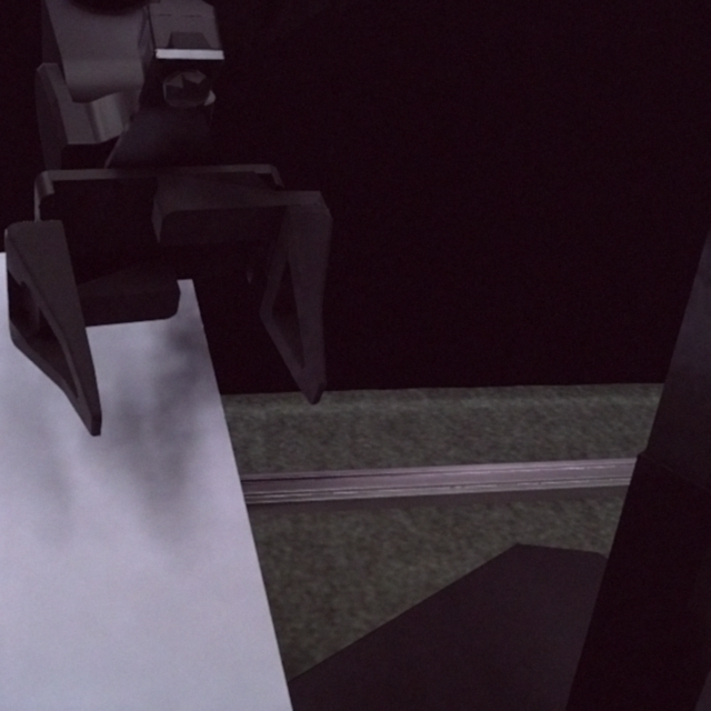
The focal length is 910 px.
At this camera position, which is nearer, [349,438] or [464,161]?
[464,161]

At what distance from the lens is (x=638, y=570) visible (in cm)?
50.8

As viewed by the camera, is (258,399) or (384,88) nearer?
(384,88)

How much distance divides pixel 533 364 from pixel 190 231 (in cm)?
139.2

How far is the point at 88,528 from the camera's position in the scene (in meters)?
0.353

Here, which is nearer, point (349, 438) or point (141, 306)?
point (141, 306)

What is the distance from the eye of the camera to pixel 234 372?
1.568m

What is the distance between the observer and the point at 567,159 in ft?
4.893

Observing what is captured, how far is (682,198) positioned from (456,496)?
665 millimetres

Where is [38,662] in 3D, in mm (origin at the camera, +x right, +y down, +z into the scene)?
(-102, 99, 292)

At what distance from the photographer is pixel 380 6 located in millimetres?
1295

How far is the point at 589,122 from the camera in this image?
147.1cm

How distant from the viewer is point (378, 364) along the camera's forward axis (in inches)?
64.10

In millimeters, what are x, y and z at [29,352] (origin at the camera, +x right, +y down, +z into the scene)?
(-132, -1, 368)

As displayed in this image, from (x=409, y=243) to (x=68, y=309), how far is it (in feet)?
3.948

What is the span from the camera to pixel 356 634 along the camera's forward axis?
1163mm

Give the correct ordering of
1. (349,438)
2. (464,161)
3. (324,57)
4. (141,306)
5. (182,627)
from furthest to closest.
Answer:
1. (349,438)
2. (464,161)
3. (324,57)
4. (141,306)
5. (182,627)

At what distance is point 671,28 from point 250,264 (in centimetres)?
119.8

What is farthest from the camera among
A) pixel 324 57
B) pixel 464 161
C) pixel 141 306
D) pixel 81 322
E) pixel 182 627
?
pixel 464 161

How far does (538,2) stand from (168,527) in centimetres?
120.0

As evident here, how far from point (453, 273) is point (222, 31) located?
3.499 feet

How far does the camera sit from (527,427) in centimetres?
166.3

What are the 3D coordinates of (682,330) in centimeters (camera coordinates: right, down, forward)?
(16.4, -1.3, 45.3)
